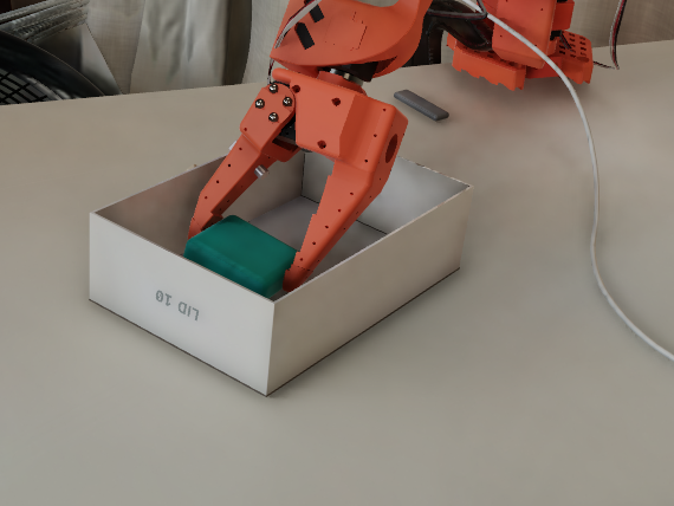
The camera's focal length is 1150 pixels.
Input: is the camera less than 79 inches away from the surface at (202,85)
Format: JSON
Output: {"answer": true}
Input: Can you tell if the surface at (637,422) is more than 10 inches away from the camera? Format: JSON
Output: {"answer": true}
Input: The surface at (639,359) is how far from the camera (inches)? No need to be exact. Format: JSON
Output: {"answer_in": 23}
